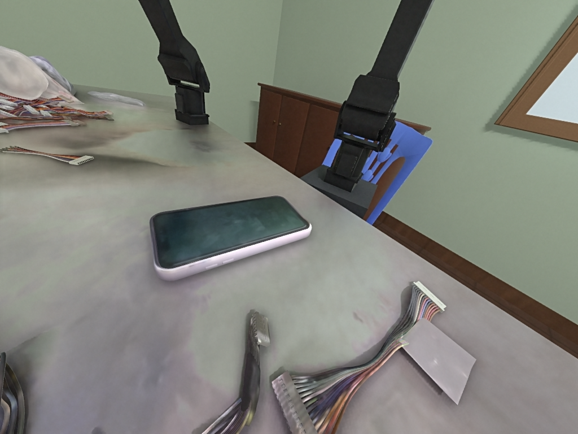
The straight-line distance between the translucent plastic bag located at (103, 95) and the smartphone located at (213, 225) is 670 mm.
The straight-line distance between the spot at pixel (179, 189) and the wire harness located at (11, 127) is 303 mm.
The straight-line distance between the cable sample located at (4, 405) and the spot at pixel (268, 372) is 119 mm.
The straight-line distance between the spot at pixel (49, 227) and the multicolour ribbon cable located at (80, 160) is 142 mm.
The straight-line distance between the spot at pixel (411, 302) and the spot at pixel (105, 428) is 210 mm.
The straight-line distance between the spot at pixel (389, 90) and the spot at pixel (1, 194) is 459 mm.
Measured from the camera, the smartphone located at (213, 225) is 184 mm away.
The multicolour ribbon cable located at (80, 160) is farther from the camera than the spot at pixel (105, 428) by 164 mm.
